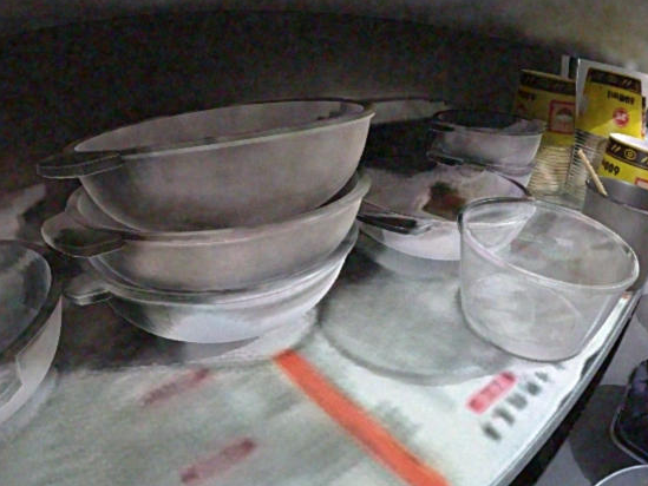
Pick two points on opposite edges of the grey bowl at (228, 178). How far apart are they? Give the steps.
Actual size: about 15.8 cm
Edges: (82, 184), (363, 149)
Size in the image = sqrt((363 - 82)^2 + (184 - 149)^2) = 283 px
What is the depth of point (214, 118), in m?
0.361
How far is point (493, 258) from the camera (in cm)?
22.0
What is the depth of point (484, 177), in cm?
42.2
